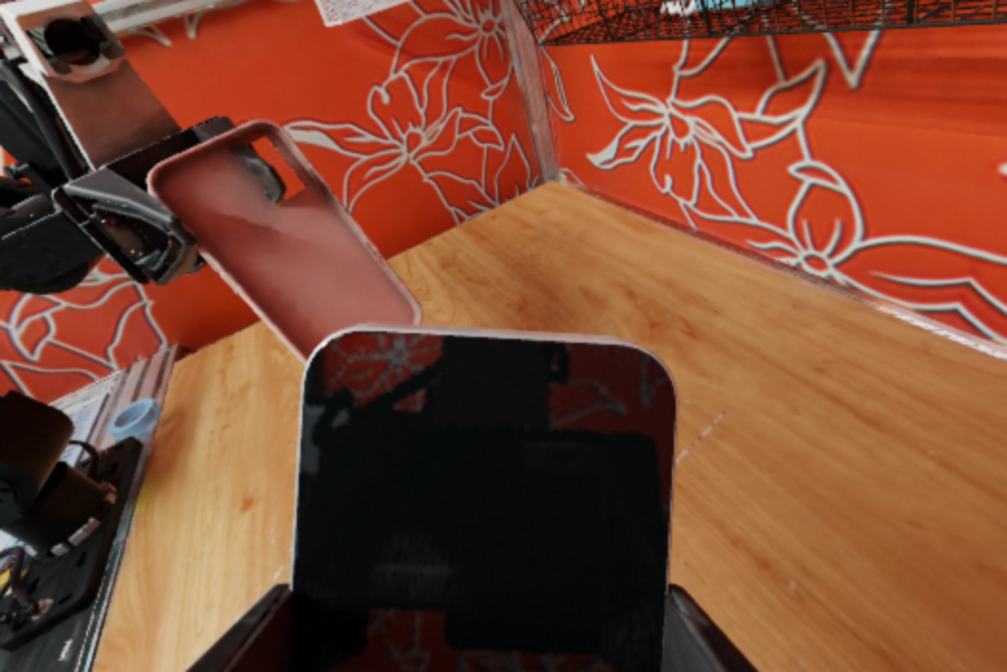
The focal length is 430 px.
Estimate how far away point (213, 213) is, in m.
0.223
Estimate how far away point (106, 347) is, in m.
0.657
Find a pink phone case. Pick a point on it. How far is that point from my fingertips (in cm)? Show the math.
Where the fingertips would meet: pixel (477, 619), depth: about 8.3 cm
Pink phone case: pixel (320, 242), depth: about 25.3 cm
Ahead = object depth - fingertip depth = 25.3 - 8.3 = 17.0 cm
Right of the fingertips: about -10.0 cm
Down from the fingertips: about -8.9 cm
Distance = sqrt(ahead^2 + right^2 + down^2) = sqrt(17.0^2 + (-10.0)^2 + (-8.9)^2) = 21.6 cm
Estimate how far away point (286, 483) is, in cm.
41.5
